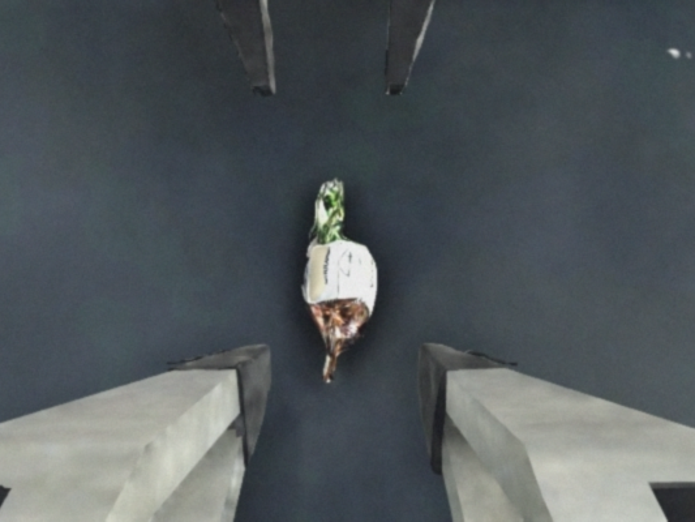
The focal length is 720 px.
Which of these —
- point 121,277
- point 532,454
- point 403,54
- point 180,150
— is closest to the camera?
point 532,454

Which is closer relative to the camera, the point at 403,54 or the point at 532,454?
the point at 532,454

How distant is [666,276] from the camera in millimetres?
220

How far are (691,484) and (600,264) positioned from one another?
0.500 ft

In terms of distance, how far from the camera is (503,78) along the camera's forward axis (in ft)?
0.870

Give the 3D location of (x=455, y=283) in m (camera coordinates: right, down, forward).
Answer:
(0.033, 0.007, 0.220)

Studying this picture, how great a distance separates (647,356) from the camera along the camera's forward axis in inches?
8.13

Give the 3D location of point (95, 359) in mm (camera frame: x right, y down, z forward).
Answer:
(-72, 28, 210)

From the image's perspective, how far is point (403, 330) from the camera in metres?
0.213

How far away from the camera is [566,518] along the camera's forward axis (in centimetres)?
7.2

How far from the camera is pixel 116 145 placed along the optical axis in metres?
0.252

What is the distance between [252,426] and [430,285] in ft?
0.304

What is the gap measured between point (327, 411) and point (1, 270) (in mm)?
112

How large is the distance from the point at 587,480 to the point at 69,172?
0.213 meters

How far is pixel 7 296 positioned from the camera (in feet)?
0.725

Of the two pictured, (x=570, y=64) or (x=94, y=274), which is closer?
(x=94, y=274)

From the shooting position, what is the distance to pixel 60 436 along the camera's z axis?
8.8 cm
